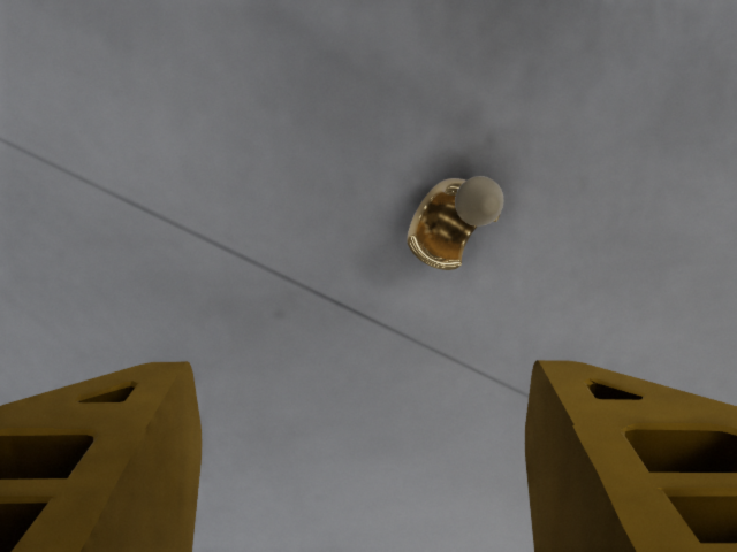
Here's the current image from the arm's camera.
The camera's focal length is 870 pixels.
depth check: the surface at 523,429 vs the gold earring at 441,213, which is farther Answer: the surface at 523,429
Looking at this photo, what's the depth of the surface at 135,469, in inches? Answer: ~2.9 in
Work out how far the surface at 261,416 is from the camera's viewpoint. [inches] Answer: ~6.2 in
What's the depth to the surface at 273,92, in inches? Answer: ~4.6 in
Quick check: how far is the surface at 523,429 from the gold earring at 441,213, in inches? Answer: ~2.0 in
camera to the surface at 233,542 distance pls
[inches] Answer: ~7.1 in
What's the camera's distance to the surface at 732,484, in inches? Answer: ~2.6 in
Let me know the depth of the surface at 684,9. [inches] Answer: ~4.3 in
